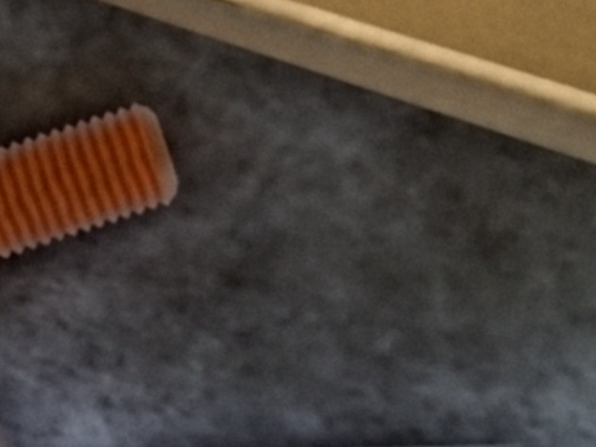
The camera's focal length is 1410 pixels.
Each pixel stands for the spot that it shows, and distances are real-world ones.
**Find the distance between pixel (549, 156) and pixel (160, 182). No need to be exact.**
0.04 meters.

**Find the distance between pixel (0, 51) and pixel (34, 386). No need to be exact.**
0.03 meters.

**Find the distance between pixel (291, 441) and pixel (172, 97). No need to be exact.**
0.03 meters.

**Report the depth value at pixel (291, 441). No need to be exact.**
0.13 meters.

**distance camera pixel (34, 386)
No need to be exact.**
0.13 meters.

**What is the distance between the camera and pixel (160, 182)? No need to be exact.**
0.12 meters.

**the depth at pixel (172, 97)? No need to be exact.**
0.13 meters.

